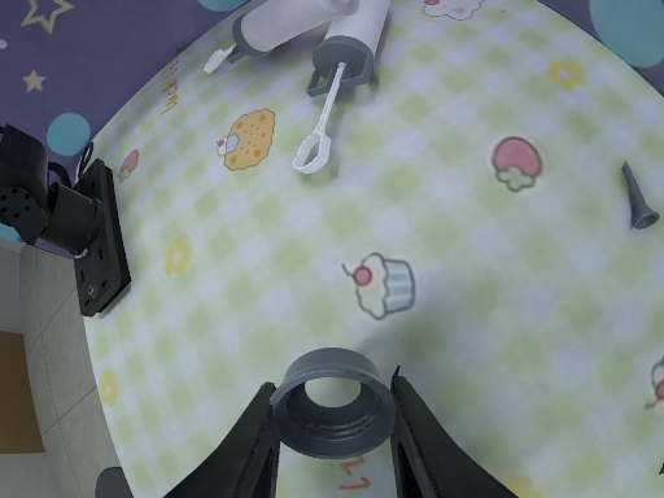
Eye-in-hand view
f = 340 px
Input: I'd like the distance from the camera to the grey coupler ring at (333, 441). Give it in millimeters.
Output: 92 mm
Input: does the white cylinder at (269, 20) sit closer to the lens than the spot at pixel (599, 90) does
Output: nope
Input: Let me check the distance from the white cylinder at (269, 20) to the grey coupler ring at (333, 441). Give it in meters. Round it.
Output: 0.31 m
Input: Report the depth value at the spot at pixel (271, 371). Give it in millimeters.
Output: 219 mm
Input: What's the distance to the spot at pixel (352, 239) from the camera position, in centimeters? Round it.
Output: 23 cm
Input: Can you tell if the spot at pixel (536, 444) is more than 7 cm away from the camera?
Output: yep
